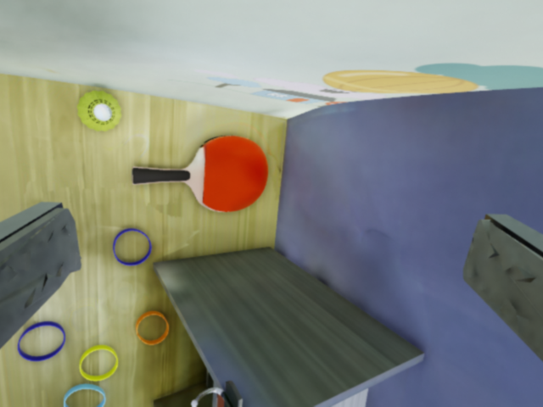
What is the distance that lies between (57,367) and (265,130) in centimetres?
57.8

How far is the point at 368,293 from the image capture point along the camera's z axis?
1.693 feet

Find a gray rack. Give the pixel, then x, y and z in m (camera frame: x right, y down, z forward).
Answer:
(285, 361), at (0.017, 0.187, 0.390)

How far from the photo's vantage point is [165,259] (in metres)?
0.64

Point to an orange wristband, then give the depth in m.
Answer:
(154, 312), 0.643 m

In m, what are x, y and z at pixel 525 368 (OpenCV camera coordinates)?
(0.252, 0.164, 0.326)

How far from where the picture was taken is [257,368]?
0.38 meters

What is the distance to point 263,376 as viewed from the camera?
0.36m

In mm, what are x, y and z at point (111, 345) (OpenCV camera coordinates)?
(-300, 267, 621)

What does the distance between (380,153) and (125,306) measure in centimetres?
52.3

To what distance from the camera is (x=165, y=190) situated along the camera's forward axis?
603 mm

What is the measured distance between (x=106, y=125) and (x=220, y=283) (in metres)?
0.31

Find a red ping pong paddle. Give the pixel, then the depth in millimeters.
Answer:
(223, 181), 641 millimeters

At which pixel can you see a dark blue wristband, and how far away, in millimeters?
(43, 324), 544 millimeters

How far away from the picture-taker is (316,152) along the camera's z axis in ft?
1.97

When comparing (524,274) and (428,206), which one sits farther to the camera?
(428,206)

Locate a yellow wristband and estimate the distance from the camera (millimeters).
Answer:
[111, 370], 628 millimeters

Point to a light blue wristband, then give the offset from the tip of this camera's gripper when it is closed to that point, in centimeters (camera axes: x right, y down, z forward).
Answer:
(93, 387), offset (-33.1, 33.3, 54.4)

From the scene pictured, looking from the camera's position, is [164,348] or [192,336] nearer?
[192,336]

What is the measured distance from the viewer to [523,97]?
29.2 cm

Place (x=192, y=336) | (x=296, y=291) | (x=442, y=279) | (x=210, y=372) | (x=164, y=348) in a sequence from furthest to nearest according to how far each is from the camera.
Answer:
(x=164, y=348), (x=296, y=291), (x=192, y=336), (x=442, y=279), (x=210, y=372)

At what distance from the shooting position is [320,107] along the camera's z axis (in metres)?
0.58

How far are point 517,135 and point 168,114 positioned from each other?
0.50 meters
